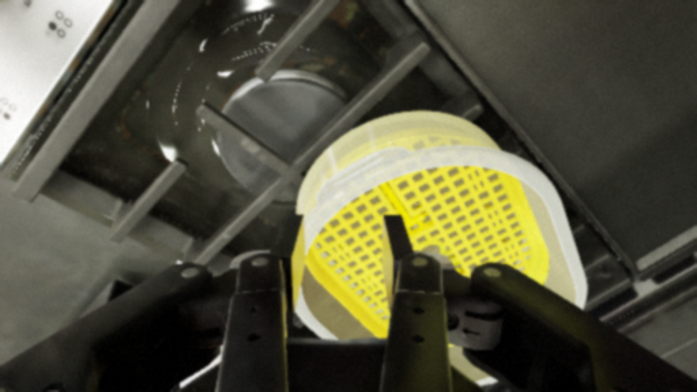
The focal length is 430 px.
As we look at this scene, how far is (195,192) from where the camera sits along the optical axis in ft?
1.188

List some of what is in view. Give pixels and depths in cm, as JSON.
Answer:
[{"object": "stove grate", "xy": [120, 210], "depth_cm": 31.7}, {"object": "clear container", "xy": [368, 159], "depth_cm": 21.5}, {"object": "yellow strainer insert", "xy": [339, 290], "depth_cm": 33.3}]

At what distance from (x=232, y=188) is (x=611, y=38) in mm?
293

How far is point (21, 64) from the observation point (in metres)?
0.251

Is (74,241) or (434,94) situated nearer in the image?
(434,94)

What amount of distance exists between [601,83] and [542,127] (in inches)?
1.79

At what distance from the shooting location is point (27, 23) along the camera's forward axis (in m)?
0.241

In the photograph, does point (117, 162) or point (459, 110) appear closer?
point (459, 110)

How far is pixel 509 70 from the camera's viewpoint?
276mm

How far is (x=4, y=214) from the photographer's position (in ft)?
1.287

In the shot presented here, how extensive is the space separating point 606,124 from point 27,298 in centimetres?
57.3

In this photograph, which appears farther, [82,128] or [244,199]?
[244,199]

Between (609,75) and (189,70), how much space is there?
0.290m

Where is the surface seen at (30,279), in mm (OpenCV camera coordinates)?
(-328, 86, 443)

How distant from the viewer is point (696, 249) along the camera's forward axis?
0.413m

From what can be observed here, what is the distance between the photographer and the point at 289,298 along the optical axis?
0.439 ft

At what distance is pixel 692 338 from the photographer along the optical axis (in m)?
0.450

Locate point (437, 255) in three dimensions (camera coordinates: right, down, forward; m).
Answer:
(0.028, 0.019, 0.137)
